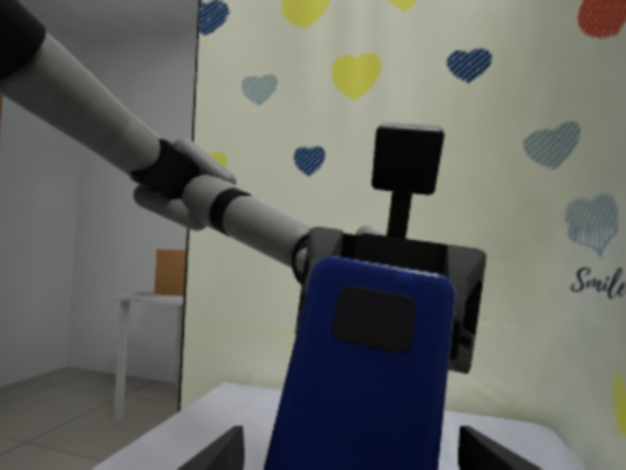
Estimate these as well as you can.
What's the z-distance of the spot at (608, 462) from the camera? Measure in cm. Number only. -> 43.3
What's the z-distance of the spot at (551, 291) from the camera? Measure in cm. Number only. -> 56.9
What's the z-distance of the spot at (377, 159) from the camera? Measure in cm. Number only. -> 21.5
